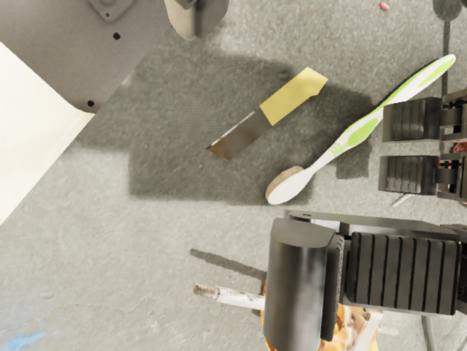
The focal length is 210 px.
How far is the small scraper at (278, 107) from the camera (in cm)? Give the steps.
Actual span ≈ 9.9 cm
Endpoints: (219, 155), (320, 74)
Span in pixels = sqrt((320 - 219)^2 + (155 - 74)^2) = 129 px
Distance = focal length * actual span / span in pixels = 210 * 9.9 / 129 = 16.1 cm
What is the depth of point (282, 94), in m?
0.16
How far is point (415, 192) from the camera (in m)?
0.12
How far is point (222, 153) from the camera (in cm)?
15.8
